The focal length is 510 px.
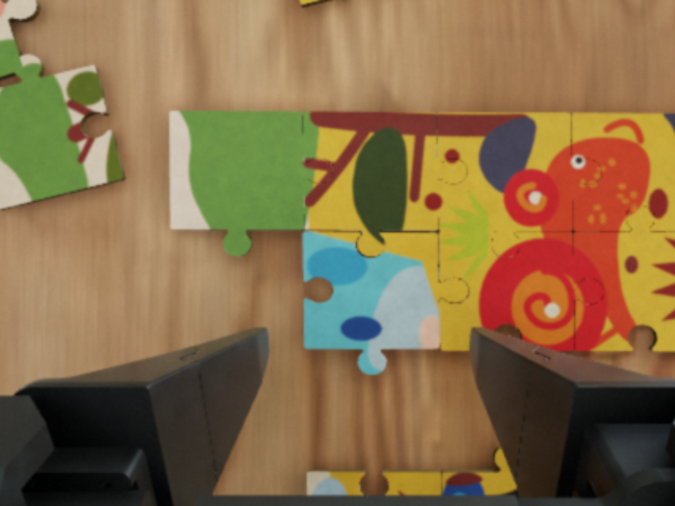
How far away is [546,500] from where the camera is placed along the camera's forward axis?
8.5 centimetres

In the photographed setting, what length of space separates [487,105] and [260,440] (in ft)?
0.58

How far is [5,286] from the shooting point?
0.774 ft

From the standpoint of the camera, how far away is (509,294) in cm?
21.3

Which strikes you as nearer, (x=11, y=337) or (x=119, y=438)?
(x=119, y=438)

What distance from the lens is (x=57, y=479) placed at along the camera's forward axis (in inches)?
4.06

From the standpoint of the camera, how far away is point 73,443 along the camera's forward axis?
10.9 centimetres

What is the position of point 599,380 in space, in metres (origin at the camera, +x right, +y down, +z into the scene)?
(0.053, 0.026, 0.098)

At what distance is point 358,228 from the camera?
221 millimetres

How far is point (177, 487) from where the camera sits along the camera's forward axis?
0.12m

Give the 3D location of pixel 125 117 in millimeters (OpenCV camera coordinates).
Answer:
(-92, -59, 236)

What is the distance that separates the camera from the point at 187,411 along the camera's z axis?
4.65 inches

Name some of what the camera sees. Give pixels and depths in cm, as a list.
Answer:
- animal jigsaw puzzle [535,209]: 21.5 cm

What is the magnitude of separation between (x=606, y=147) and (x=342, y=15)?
0.423ft

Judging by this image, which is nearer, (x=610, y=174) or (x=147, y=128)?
(x=610, y=174)

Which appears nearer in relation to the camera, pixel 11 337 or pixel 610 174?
pixel 610 174

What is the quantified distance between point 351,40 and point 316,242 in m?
0.09

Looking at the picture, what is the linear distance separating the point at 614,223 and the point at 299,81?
150 mm
